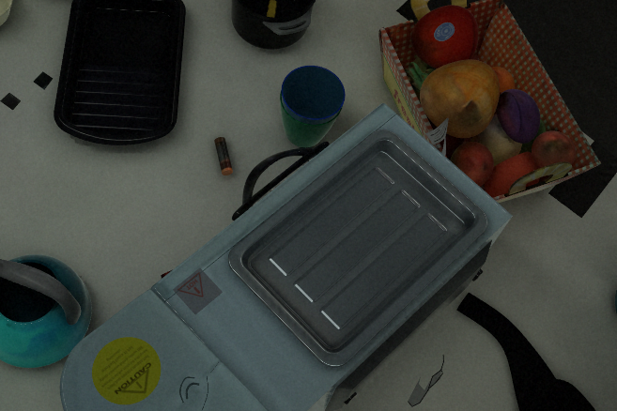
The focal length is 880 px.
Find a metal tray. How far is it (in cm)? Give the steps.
Location: (377, 216)
Edge pixels: (306, 186), (413, 299)
Apparent size = sqrt((413 - 306)^2 + (299 - 186)^2) = 156 px
True size: about 15.0 cm
Distance = focal length * true size / apparent size = 880 * 15.0 / 156 = 84.6 cm
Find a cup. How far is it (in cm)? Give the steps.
Location: (306, 95)
Edge pixels: (281, 95), (345, 95)
Apparent size = 345 - 281 = 64 px
True size: about 7.9 cm
Distance = focal length * true size / apparent size = 880 * 7.9 / 64 = 108.6 cm
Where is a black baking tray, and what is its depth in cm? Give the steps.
Location: (115, 58)
Edge pixels: (62, 59), (181, 69)
Apparent size = sqrt((181 - 62)^2 + (69 - 59)^2) = 119 px
True size: about 15.4 cm
Distance = focal length * true size / apparent size = 880 * 15.4 / 119 = 113.9 cm
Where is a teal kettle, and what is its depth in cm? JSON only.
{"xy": [37, 325], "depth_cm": 92.8}
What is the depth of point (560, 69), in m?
2.20
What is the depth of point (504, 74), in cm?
113.6
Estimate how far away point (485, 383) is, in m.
1.00
